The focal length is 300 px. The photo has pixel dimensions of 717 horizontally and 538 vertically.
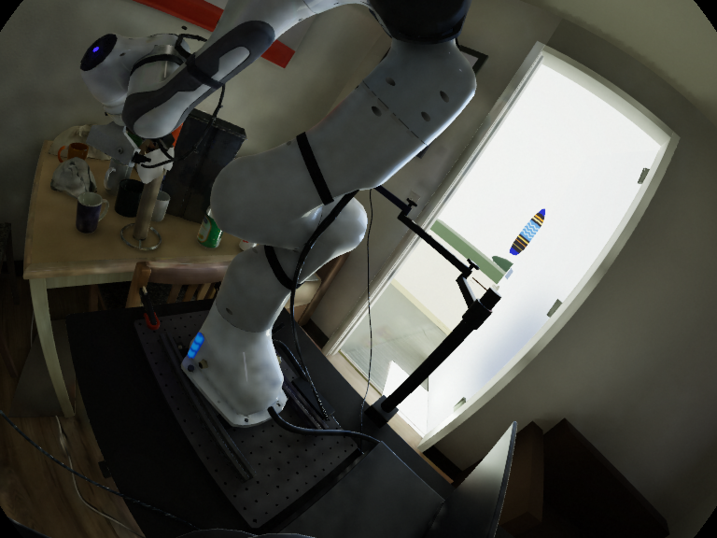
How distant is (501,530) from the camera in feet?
1.628

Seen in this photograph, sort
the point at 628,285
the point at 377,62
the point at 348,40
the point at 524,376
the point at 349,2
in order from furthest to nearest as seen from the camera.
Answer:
the point at 377,62 → the point at 348,40 → the point at 524,376 → the point at 628,285 → the point at 349,2

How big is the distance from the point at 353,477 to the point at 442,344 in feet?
1.066

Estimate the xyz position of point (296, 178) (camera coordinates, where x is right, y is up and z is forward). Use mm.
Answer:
(-68, 99, 312)

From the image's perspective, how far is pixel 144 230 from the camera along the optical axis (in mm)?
677

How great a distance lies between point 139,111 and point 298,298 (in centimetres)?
147.7

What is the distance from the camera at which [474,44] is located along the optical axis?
1.338 meters

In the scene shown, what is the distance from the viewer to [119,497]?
1.898ft

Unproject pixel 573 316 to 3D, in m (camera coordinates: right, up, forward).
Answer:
(1.087, -0.238, 1.210)

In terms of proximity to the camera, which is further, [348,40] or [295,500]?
[348,40]

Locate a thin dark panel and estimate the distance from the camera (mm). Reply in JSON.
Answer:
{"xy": [462, 506], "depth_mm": 304}

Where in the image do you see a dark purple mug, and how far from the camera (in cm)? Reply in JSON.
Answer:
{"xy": [89, 214], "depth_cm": 53.4}

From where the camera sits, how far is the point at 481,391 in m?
1.535

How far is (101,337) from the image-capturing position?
40.8 cm

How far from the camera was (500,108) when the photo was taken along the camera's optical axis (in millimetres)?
1314

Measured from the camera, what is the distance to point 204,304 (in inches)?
26.27

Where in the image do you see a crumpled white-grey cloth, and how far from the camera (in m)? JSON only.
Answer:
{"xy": [66, 173], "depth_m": 0.579}

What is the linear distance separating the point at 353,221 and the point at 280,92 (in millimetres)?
1535

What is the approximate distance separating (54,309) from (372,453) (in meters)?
1.619

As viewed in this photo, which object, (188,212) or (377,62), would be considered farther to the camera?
(377,62)
